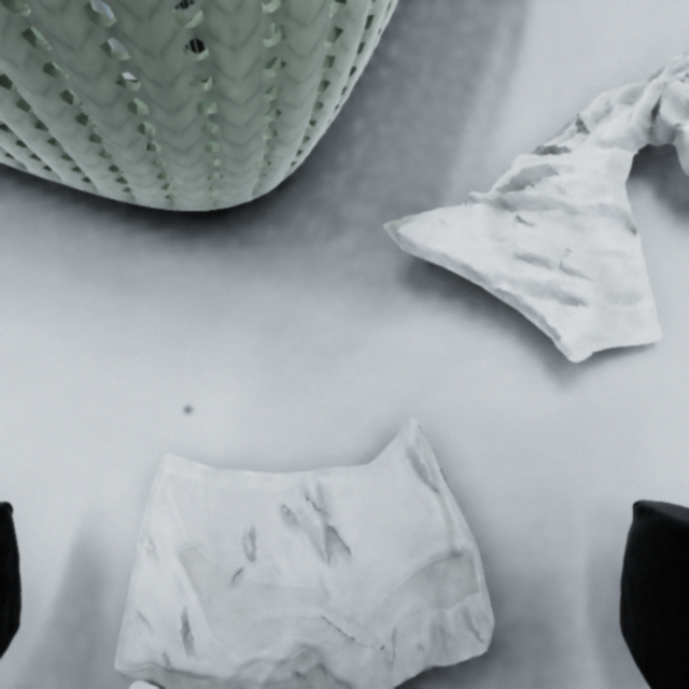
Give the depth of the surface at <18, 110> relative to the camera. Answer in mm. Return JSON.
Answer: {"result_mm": 92}
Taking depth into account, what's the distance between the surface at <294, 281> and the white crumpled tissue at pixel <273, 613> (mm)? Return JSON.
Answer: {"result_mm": 70}
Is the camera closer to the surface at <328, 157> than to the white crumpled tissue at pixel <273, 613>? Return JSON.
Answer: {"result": false}
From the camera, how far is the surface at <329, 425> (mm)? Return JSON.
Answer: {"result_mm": 120}
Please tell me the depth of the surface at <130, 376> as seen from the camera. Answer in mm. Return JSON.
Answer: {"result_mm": 123}
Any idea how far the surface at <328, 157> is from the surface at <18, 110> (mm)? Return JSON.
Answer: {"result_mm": 71}
